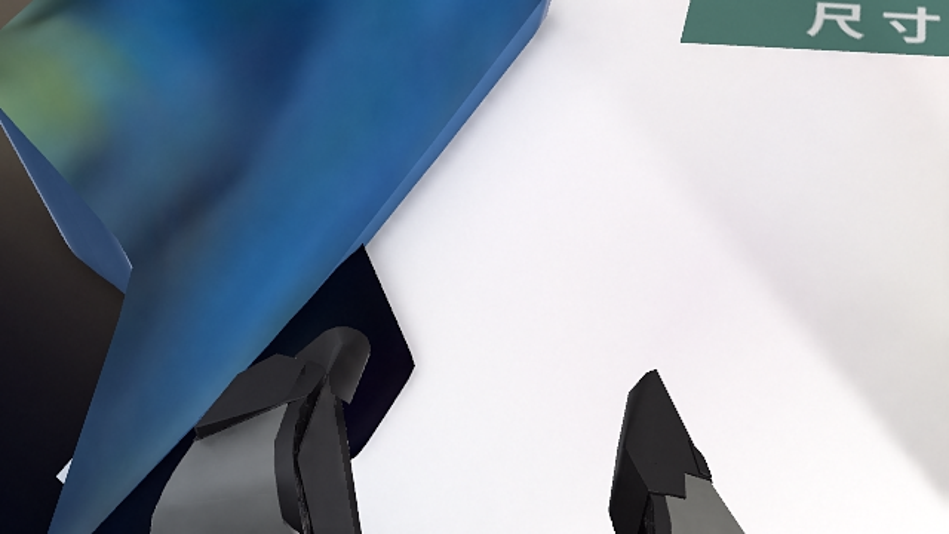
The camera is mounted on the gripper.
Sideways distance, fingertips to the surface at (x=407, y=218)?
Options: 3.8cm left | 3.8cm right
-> 3.8cm left
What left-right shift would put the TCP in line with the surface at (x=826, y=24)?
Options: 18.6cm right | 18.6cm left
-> 18.6cm right
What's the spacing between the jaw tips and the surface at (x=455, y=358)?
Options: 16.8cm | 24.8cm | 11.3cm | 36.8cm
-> 16.8cm
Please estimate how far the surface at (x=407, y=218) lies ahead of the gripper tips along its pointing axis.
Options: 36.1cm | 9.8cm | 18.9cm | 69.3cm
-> 18.9cm
